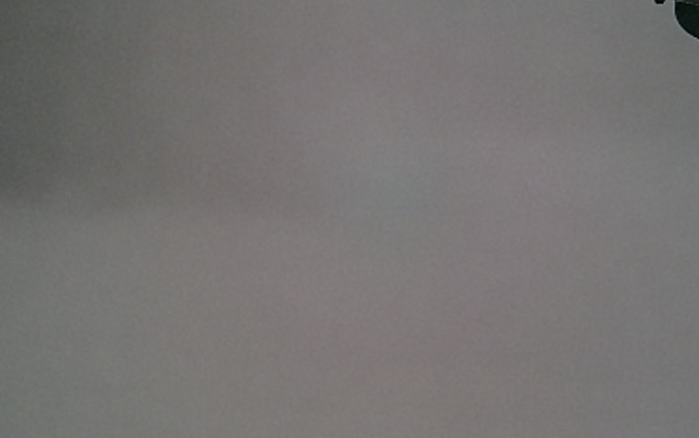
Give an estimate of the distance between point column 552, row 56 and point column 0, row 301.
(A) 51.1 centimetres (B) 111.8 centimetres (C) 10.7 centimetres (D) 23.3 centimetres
C
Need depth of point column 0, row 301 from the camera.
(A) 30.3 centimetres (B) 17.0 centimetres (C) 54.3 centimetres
C
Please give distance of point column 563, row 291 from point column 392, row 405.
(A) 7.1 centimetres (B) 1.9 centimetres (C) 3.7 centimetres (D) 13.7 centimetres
C
